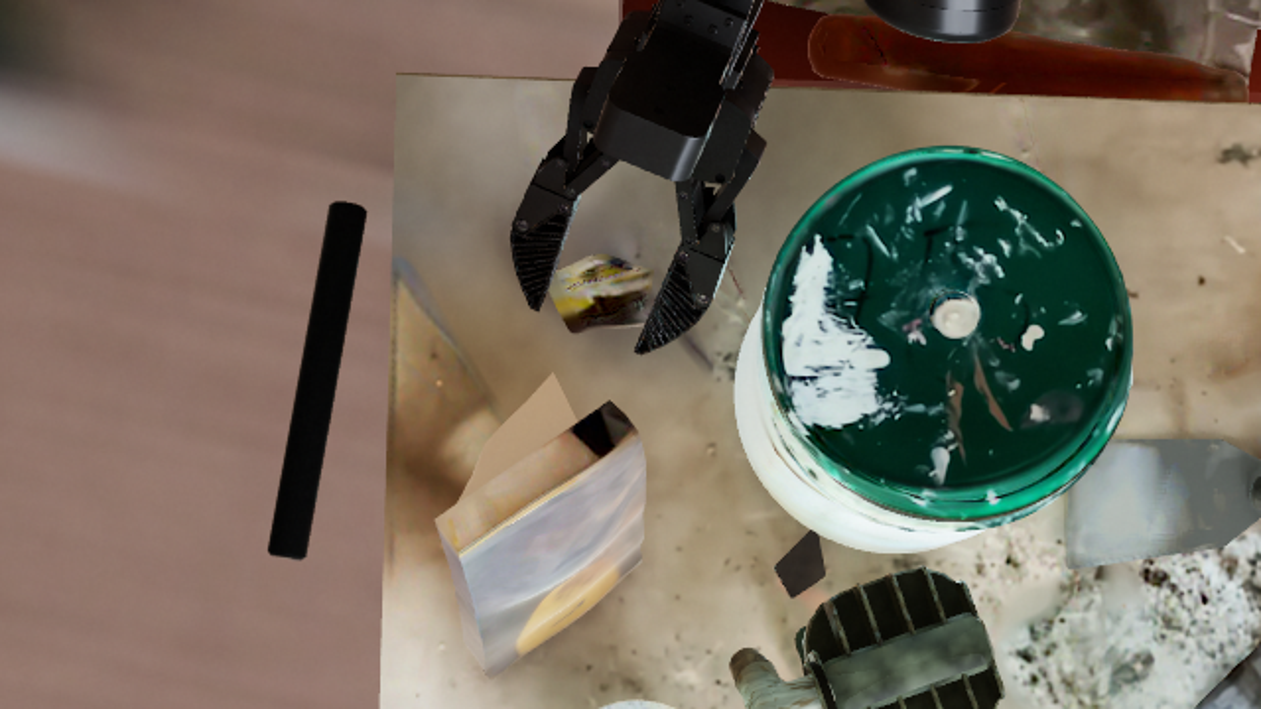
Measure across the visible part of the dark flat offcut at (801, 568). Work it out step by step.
Physical span ≈ 2.9 cm
Opposite edges: (784, 586), (821, 549)
Span in the image = sqrt((821 - 784)^2 + (586 - 549)^2) = 52 px
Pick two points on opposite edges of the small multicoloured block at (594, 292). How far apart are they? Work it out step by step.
Physical span ≈ 5.1 cm
Opposite edges: (551, 297), (651, 287)
Span in the image = sqrt((651 - 551)^2 + (297 - 287)^2) = 100 px
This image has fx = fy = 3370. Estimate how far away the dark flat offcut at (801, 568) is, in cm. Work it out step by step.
Depth = focal length * physical span / span in the image = 3370 * 2.9 / 52 = 187.9 cm
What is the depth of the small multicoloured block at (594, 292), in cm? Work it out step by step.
Depth = focal length * physical span / span in the image = 3370 * 5.1 / 100 = 171.9 cm
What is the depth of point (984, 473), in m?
1.636
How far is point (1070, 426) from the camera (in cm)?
164.2
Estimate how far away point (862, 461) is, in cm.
163.4
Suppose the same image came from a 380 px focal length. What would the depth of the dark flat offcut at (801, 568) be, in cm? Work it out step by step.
Depth = focal length * physical span / span in the image = 380 * 2.9 / 52 = 21.2 cm
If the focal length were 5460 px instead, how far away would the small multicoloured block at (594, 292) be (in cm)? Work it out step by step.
Depth = focal length * physical span / span in the image = 5460 * 5.1 / 100 = 278.5 cm
